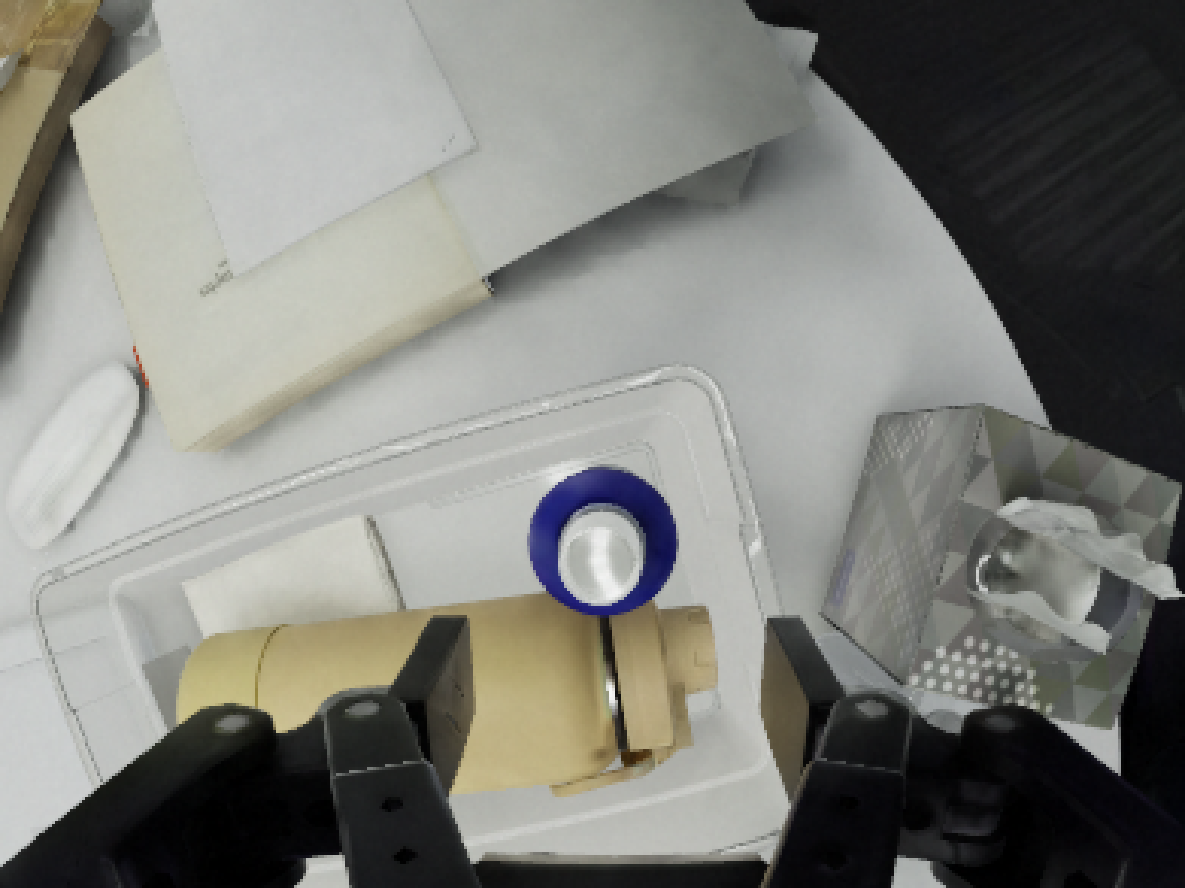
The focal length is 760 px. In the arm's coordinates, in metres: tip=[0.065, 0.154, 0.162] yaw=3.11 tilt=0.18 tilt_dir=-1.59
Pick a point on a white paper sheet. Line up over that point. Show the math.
White paper sheet: pixel (316, 110)
Going straight down, the gripper lands at: (614, 596)
Gap right in the image: about -0.153 m
Gap up in the image: about 0.224 m
Image right, in the arm's axes = (cos(yaw), sin(yaw)) = (cos(3.11), sin(3.11)) = (-1.000, 0.032)
Image up, in the arm's axes = (-sin(yaw), cos(yaw)) = (-0.032, -1.000)
Move = gap right * image right + gap up * image up = -0.153 * (-1.000, 0.032) + 0.224 * (-0.032, -1.000) = (0.146, -0.229) m
Goal = tip + move = (0.065, 0.154) + (0.146, -0.229) = (0.211, -0.075) m
Length of the move = sqrt(0.146^2 + (-0.229)^2) = 0.272 m
Lined up before moving (within 0.02 m)? 0.272 >= 0.02, so no
